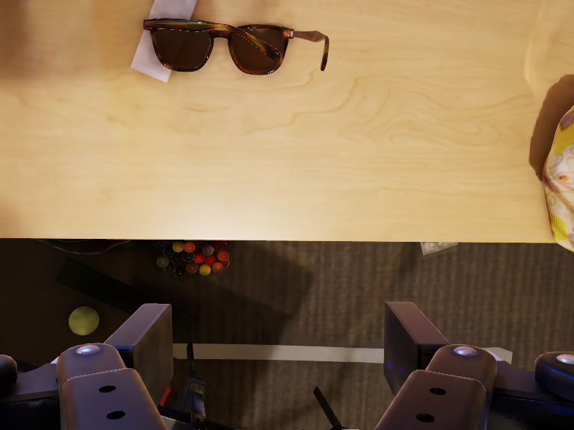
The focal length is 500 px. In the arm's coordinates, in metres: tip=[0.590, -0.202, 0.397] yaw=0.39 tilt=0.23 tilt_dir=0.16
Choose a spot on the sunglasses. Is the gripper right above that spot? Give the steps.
Sunglasses: pixel (269, 46)
Going straight down, the gripper lands at: (205, 203)
Offset right in the picture ≈ 0.048 m
Offset up in the picture ≈ 0.135 m
Picture right, in the arm's axes = (cos(yaw), sin(yaw)) = (cos(0.39), sin(0.39)) = (0.925, 0.380)
Picture up, in the arm's axes = (-sin(yaw), cos(yaw)) = (-0.380, 0.925)
Move = offset right * picture right + offset up * picture up = 0.048 * (0.925, 0.380) + 0.135 * (-0.380, 0.925) = (-0.007, 0.143) m
Goal = tip + move = (0.590, -0.202) + (-0.007, 0.143) = (0.583, -0.059) m
Distance to move = sqrt((-0.007)^2 + 0.143^2) = 0.143 m
Lined up (within 0.02 m)? 0.143 >= 0.02, so no
